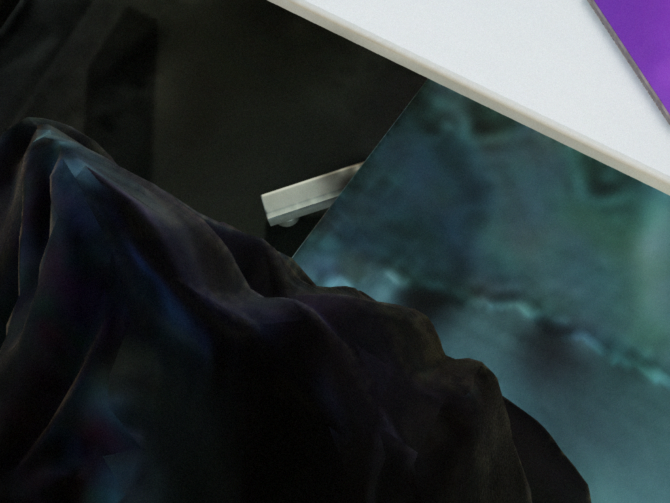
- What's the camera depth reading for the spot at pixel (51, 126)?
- 58.6 cm
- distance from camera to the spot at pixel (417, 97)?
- 102.9 cm
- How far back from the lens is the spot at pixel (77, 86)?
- 158.2 cm
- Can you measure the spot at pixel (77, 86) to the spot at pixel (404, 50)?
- 87.4 cm
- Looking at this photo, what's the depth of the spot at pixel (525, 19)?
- 76.7 cm
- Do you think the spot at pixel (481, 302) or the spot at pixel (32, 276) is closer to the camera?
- the spot at pixel (32, 276)
